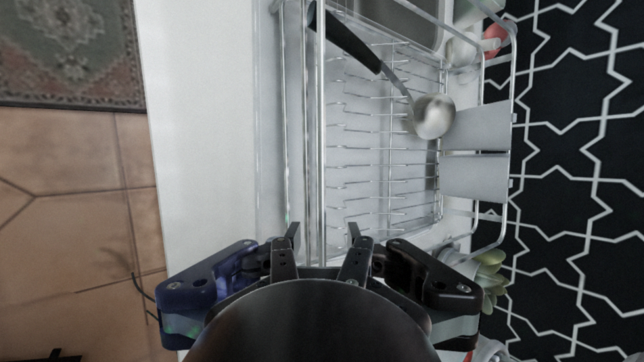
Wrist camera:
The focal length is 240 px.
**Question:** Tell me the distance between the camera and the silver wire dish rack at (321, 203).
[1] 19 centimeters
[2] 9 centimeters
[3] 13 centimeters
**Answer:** [1]

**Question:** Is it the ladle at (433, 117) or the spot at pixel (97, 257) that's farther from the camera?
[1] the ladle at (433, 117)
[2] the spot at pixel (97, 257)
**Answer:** [2]

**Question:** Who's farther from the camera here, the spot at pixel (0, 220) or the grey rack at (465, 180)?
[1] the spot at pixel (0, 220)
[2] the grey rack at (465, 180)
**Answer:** [1]

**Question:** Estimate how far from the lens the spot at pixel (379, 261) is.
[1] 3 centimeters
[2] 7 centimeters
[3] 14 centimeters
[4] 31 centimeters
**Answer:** [3]

